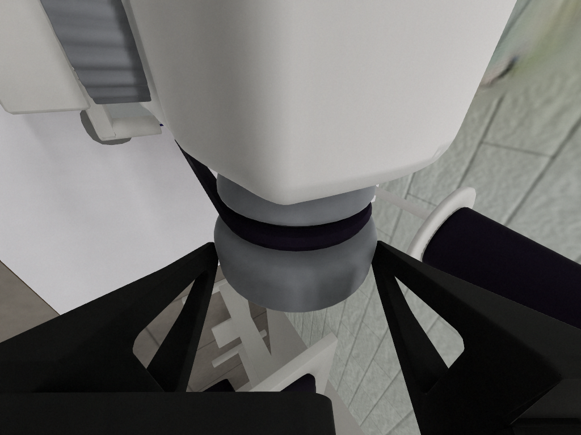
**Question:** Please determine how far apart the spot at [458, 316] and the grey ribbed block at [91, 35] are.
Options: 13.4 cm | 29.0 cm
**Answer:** 13.4 cm

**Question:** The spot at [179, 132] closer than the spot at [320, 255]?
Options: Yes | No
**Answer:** Yes

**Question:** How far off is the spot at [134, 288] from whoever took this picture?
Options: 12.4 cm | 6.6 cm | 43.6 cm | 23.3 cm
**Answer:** 6.6 cm

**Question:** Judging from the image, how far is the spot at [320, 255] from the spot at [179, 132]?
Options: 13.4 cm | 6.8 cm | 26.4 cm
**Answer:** 6.8 cm

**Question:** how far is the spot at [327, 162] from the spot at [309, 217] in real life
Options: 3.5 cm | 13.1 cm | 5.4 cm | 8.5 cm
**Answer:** 3.5 cm

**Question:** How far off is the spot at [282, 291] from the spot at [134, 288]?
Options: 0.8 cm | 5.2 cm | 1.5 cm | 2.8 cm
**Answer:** 5.2 cm

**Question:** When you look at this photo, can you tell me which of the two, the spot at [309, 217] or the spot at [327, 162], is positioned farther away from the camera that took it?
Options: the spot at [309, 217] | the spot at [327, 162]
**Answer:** the spot at [309, 217]

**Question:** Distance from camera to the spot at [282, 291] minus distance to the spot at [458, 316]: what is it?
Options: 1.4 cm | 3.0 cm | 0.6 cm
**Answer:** 3.0 cm

